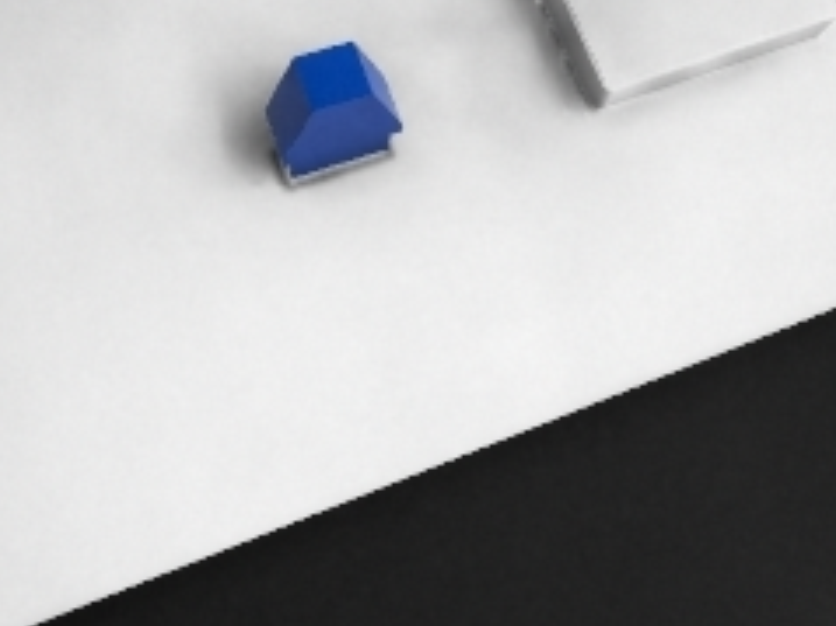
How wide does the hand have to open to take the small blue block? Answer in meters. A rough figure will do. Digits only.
0.02

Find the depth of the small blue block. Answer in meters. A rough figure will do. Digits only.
0.13

